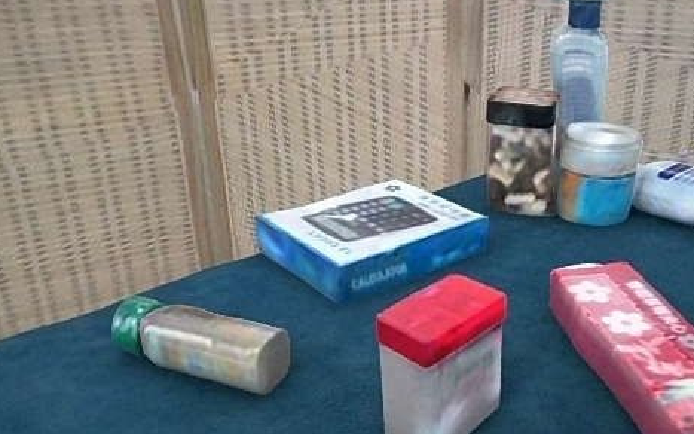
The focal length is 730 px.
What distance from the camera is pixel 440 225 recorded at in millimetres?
582

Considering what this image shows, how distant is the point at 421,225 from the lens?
58.3 centimetres

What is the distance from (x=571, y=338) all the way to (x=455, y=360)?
0.14 m

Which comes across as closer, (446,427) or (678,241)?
(446,427)

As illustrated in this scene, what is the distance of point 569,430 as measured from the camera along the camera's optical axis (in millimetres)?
391

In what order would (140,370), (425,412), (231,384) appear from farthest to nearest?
(140,370) → (231,384) → (425,412)

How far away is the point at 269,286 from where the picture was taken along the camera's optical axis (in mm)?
567

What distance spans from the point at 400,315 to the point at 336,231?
21.6cm

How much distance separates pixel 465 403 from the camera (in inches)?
15.02

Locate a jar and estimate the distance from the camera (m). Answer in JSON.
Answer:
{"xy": [595, 196], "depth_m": 0.627}

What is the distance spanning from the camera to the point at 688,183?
0.62m

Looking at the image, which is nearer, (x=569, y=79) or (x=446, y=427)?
(x=446, y=427)

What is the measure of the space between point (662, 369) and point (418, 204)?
281 mm

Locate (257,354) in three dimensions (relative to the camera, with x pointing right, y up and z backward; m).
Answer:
(-0.050, -0.079, -0.421)

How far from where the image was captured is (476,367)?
38.1cm

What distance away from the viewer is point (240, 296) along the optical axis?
1.818 ft

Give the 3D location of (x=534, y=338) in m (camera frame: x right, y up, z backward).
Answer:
(0.126, -0.081, -0.479)

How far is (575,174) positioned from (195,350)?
14.43 inches
